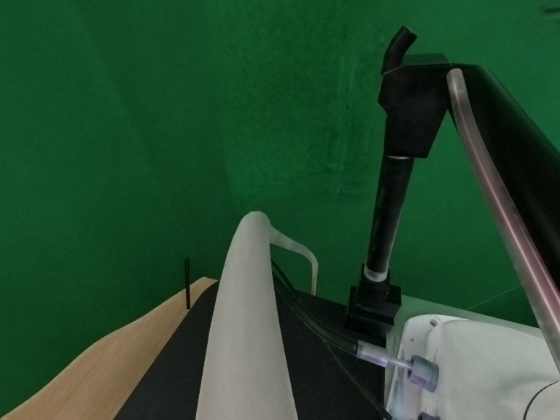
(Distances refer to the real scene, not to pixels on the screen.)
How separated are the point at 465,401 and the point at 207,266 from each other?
1.133 metres

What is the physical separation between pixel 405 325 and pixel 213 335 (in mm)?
330

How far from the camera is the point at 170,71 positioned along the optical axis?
1.956 ft

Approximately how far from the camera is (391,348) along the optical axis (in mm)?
275

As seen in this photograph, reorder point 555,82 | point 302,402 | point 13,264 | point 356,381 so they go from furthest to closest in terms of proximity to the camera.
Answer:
point 13,264
point 555,82
point 302,402
point 356,381

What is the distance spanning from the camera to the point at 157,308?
116.2 cm

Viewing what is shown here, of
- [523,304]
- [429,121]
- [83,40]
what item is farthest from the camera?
[523,304]

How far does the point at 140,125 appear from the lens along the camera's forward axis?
2.431ft

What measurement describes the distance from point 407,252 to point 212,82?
689 millimetres

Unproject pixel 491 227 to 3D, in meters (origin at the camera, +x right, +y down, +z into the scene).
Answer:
(0.493, 0.040, 0.571)

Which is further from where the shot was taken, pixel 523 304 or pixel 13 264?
pixel 13 264

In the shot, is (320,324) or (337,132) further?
(337,132)

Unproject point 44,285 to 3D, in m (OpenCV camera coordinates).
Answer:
(-0.790, 0.253, 0.819)

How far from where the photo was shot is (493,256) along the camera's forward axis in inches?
24.40

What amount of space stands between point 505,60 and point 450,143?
0.481 feet

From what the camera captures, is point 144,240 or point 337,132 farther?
point 144,240

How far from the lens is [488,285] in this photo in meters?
0.680

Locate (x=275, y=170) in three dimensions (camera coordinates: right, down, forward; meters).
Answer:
(-0.013, -0.108, 0.677)

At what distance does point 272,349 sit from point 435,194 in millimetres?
659

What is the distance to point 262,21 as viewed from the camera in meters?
0.460

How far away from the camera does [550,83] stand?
0.387 m

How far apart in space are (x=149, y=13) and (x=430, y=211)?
0.781 meters

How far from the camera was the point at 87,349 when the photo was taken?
3.421 feet
